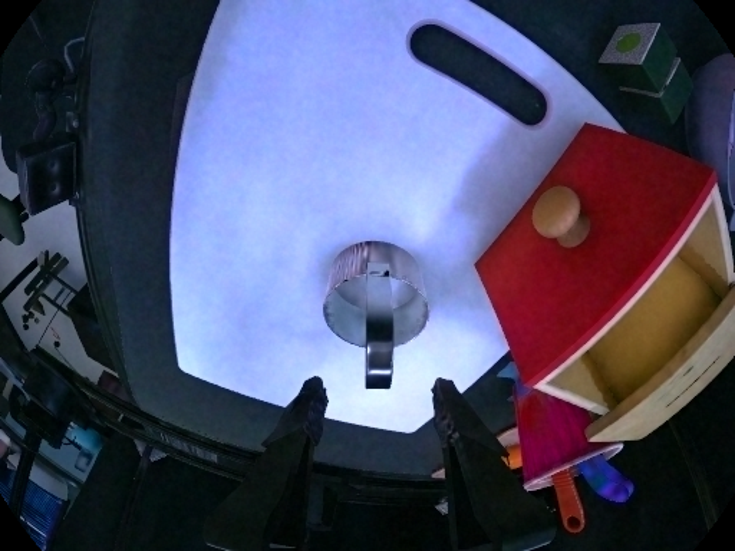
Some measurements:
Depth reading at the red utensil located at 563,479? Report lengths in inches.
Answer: 7.4 in
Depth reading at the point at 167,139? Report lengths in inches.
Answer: 5.2 in
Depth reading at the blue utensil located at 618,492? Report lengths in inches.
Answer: 5.7 in
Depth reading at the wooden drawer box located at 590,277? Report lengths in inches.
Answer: 3.6 in
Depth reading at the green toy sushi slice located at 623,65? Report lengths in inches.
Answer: 3.2 in
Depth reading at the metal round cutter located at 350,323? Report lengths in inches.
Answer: 7.1 in
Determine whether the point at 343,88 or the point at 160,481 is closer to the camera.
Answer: the point at 343,88
